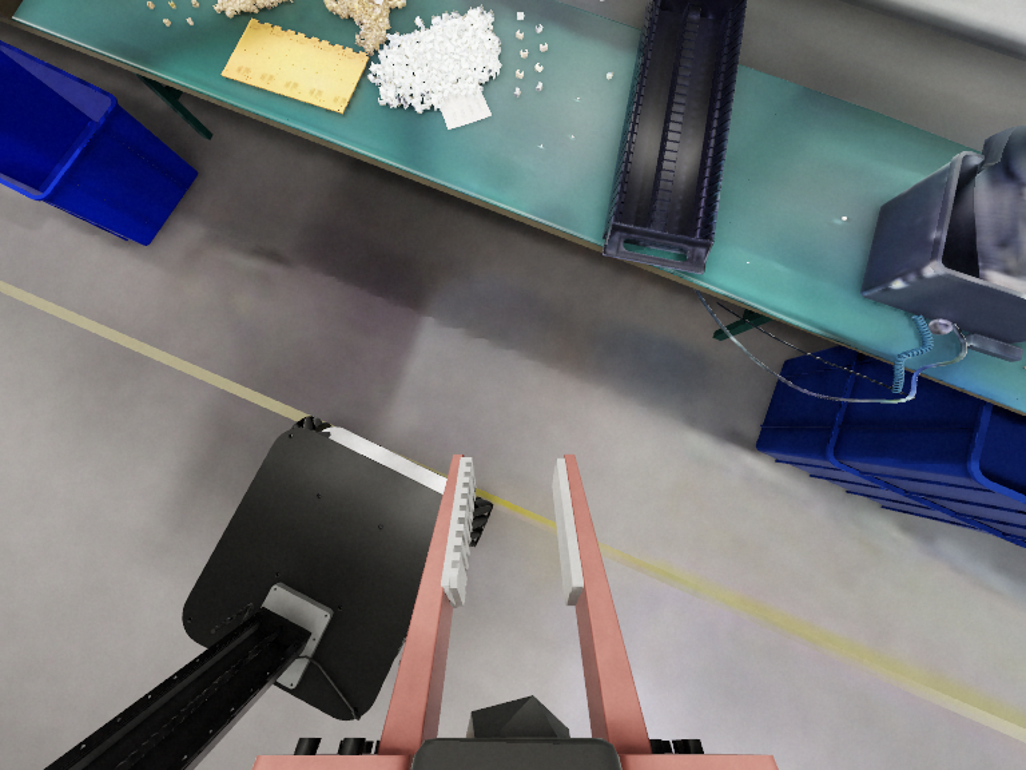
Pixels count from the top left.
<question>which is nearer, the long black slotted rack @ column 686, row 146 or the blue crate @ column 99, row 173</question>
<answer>the long black slotted rack</answer>
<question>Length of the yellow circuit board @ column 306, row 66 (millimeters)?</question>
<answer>203 millimetres</answer>
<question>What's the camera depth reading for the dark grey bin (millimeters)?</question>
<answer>386 millimetres</answer>
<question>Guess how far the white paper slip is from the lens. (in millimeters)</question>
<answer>475 millimetres</answer>
